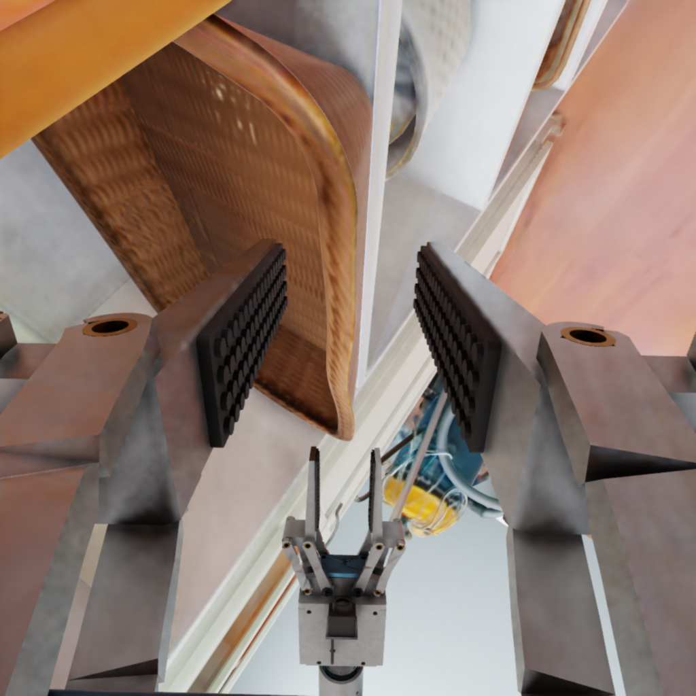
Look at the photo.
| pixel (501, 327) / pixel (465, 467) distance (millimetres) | 2046 |
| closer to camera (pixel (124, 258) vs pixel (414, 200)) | pixel (124, 258) |
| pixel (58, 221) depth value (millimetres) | 423 |
